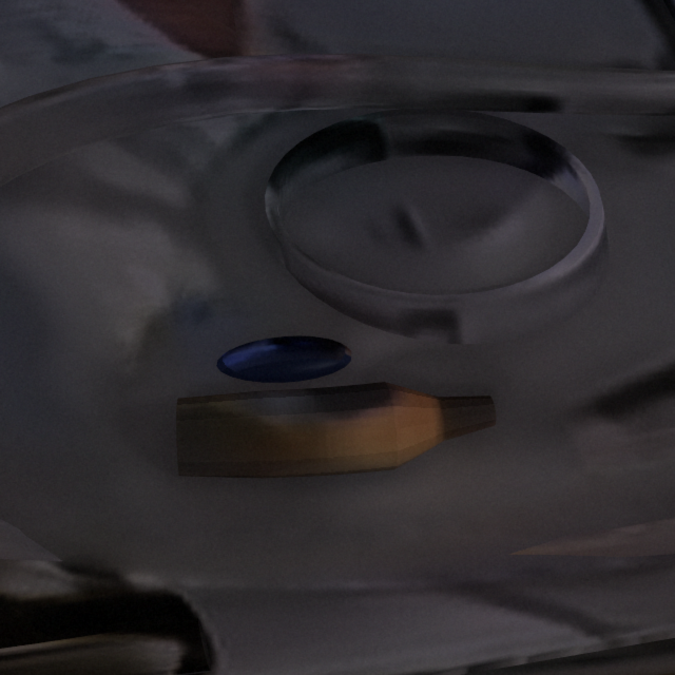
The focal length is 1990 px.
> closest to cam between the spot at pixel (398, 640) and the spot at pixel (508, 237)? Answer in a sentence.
The spot at pixel (398, 640) is nearer.
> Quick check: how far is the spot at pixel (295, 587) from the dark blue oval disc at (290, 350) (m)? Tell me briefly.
approx 0.070 metres
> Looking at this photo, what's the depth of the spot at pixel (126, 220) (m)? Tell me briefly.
0.509 metres or so.
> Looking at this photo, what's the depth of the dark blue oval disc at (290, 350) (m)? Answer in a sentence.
The camera is 0.469 metres from the dark blue oval disc at (290, 350).
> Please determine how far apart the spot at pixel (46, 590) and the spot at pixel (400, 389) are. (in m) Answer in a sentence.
It's about 0.090 metres.
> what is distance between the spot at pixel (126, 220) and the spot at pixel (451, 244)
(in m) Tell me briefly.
Approximately 0.083 metres.
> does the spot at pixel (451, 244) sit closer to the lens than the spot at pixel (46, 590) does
nope
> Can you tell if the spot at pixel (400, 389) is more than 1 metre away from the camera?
nope
